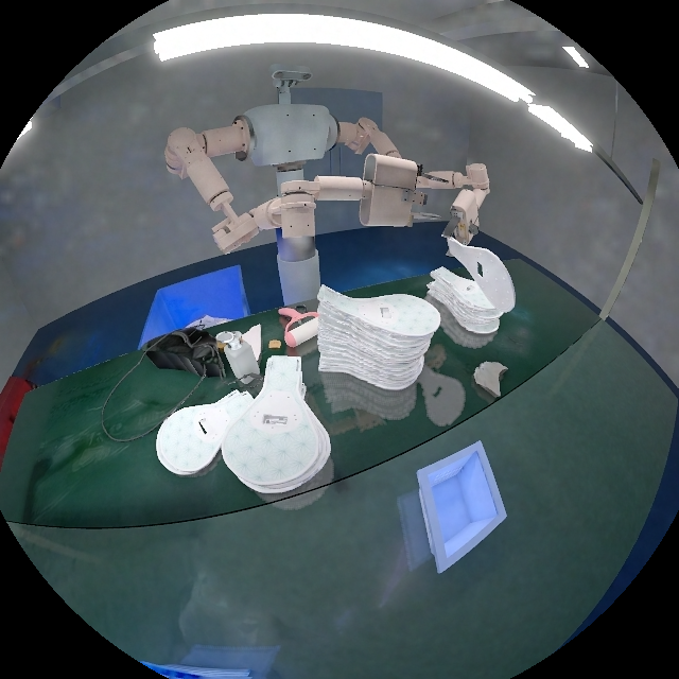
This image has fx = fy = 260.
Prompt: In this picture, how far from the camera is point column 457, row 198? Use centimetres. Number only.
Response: 62.9

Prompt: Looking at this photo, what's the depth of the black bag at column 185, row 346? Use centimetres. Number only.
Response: 62.2

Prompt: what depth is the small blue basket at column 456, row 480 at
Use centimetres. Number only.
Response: 43.3

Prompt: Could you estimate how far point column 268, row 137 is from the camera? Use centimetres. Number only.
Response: 62.7

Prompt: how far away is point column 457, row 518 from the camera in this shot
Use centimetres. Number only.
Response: 37.4

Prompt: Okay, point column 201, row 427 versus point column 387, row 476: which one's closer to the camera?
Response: point column 387, row 476

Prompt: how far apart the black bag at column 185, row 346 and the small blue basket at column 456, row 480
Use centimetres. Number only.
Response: 72.5

